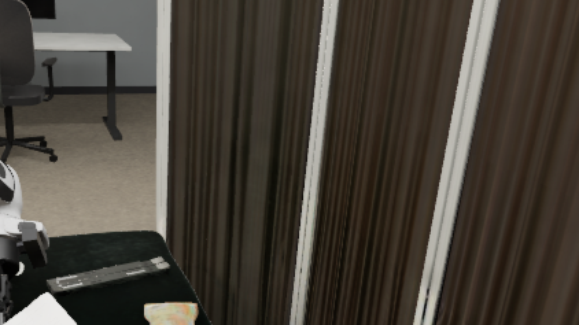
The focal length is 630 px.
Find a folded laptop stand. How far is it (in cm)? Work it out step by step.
Position in the image: (106, 273)
Edge pixels: (48, 289), (168, 264)
Apparent size = √((168 - 48)² + (289 - 264)²) = 123 px
True size ≈ 28.0 cm
Distance from the camera = focal length · true size / apparent size = 630 · 28.0 / 123 = 143.4 cm
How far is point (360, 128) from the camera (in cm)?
150.9
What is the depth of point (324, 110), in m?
1.64
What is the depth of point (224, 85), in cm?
179.2
